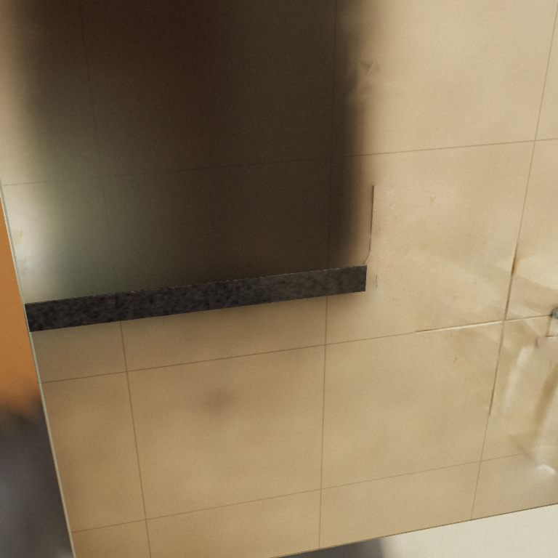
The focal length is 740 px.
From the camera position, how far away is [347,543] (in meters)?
2.213

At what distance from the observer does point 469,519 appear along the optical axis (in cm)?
229.0
